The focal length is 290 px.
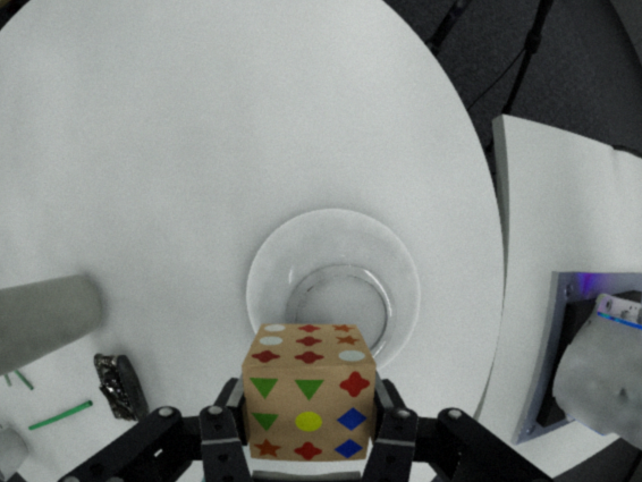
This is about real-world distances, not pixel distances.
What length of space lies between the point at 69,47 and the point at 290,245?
0.435m

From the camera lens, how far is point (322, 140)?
0.856ft

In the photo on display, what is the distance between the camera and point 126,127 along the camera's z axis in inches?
9.92

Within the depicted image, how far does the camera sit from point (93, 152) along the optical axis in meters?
0.251

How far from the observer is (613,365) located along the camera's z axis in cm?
18.4

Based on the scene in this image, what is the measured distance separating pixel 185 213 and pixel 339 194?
147mm

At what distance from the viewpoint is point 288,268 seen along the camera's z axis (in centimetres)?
19.5

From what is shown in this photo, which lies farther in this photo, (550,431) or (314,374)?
(550,431)

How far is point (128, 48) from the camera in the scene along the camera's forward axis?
24.6 centimetres

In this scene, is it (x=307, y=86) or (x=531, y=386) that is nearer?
(x=307, y=86)

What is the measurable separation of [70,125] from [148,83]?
0.122 m

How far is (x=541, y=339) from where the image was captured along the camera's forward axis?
0.924 feet

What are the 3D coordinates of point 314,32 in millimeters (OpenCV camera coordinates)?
(-5, -219, 255)

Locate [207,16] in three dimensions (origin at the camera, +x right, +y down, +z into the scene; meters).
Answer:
(-0.129, -0.256, 0.249)

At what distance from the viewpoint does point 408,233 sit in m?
0.267

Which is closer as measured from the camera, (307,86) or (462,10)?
(307,86)

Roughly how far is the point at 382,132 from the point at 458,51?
114.8 centimetres
